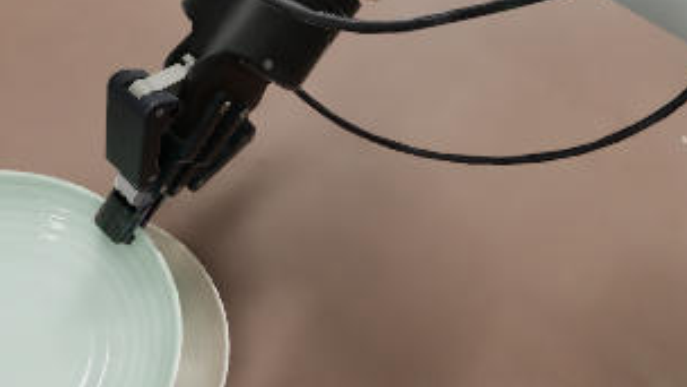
Next, the distance between point x=613, y=322 and point x=154, y=23.
Options: 224.9 cm | 23.1 cm | 105.3 cm | 49.3 cm
49.3 cm

Find the distance between point x=613, y=322 and the camera.
Options: 87.7 cm | 51.5 cm | 149.5 cm
51.5 cm

Using depth, how far is point x=374, y=73 from point x=358, y=37?
Options: 5.4 cm | 3.6 cm
5.4 cm

For this image, is point x=77, y=252 less than 10 cm away from the camera?
Options: Yes | No
No

How far is point x=77, y=252 away from point x=550, y=302?
Options: 13.4 cm | 8.0 cm | 37.7 cm | 22.5 cm
37.7 cm

From this vantage point, how far off is point x=358, y=37?
Options: 39.0 cm | 63.7 cm
63.7 cm

How much further from the camera does point x=374, y=73 appear to be than point x=550, y=302?
Options: 6.1 cm | 10.4 cm | 17.8 cm
10.4 cm

Depth reading at point x=154, y=23?
Options: 55.5 cm | 16.5 cm | 30.3 cm
55.5 cm

